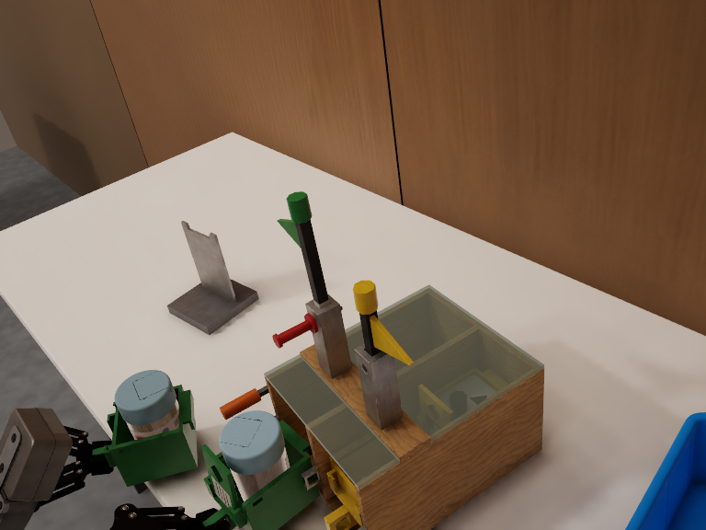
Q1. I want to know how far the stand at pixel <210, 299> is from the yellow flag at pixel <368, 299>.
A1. 43 centimeters

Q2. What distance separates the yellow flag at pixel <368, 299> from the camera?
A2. 43 centimeters

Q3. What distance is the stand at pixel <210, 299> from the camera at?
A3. 82 centimeters

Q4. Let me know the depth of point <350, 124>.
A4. 97 centimeters

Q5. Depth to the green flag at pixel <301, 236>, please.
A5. 48 centimeters

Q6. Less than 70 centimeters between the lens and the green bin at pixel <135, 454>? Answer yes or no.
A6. yes

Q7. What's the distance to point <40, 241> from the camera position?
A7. 103 centimeters

